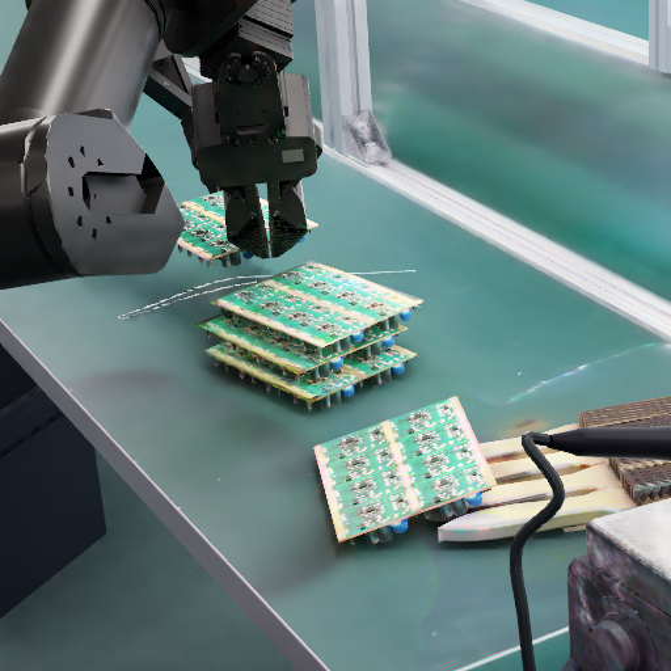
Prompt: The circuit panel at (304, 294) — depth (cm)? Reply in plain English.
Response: It's about 129 cm away.

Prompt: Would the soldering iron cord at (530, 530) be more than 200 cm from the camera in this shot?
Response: no

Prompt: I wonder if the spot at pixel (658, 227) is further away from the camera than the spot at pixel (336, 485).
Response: yes

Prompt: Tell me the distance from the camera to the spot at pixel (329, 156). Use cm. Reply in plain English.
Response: Its depth is about 170 cm.

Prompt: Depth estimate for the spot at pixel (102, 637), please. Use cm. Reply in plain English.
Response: Around 231 cm.

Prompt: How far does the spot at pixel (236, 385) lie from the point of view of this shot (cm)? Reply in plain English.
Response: Somewhere near 126 cm.

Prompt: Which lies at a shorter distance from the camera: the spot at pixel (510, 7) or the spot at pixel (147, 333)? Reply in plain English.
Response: It looks like the spot at pixel (147, 333) is nearer.

